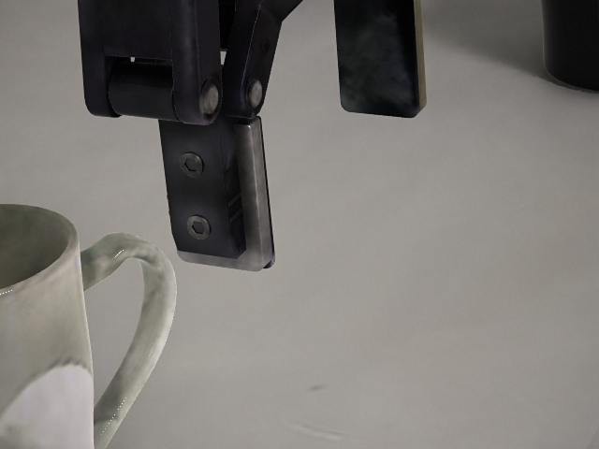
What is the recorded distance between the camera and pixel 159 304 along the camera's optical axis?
644mm

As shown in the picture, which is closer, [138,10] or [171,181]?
[138,10]

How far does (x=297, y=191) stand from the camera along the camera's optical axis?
87.2 cm

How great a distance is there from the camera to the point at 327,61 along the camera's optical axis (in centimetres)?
102.2

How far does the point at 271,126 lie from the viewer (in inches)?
37.26

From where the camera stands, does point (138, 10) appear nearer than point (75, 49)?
Yes

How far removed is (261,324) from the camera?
0.759 m

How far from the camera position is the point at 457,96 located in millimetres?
956

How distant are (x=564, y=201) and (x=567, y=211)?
0.011 meters

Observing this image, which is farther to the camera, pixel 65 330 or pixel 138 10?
pixel 65 330

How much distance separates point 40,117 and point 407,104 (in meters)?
0.519

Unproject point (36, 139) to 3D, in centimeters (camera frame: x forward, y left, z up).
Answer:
(96.4, 13.1, 4.2)

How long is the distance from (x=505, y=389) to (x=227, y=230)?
0.294 metres

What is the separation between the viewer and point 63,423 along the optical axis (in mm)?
602

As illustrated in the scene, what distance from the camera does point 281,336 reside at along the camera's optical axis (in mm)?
748

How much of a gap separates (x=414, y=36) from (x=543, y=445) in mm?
213

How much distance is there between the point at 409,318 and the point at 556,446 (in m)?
0.112

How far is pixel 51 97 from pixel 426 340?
1.161 feet

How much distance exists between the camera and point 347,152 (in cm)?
90.6

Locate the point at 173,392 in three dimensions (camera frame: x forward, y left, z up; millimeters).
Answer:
(717, 47, -62)

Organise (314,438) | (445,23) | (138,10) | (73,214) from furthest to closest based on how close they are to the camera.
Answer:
(445,23)
(73,214)
(314,438)
(138,10)

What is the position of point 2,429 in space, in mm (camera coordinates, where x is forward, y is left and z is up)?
(589, 91, -63)

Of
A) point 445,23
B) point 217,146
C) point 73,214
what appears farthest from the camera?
point 445,23
